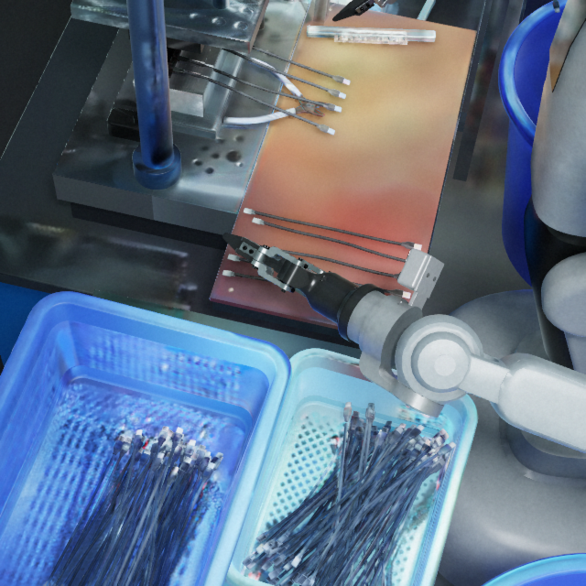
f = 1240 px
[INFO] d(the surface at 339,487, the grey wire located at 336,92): 2 feet
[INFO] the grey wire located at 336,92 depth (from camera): 6 feet
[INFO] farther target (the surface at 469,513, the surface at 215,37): the surface at 469,513
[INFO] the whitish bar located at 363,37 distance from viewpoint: 6 feet
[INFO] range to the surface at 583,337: 6 feet
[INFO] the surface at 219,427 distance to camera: 5 feet
